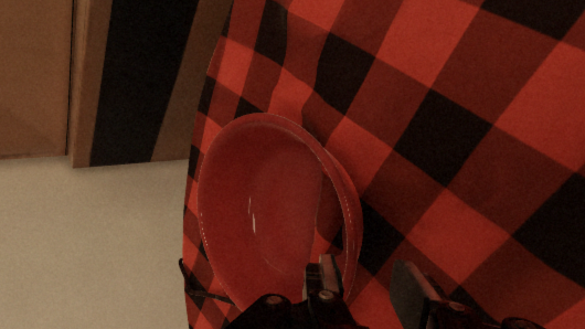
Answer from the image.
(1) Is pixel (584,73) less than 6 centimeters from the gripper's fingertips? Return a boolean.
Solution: False
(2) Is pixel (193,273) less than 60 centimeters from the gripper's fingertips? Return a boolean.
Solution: True
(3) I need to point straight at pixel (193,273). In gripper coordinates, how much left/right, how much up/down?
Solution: Left by 15.9 centimeters / down by 13.6 centimeters
